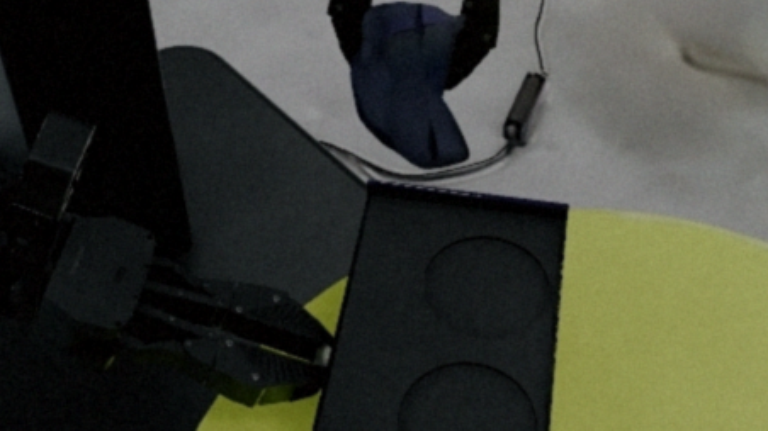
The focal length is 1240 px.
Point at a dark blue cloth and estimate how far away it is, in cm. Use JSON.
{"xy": [398, 31], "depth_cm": 87.9}
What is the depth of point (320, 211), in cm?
145.8
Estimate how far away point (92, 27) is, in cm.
112.4
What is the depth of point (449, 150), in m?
0.85
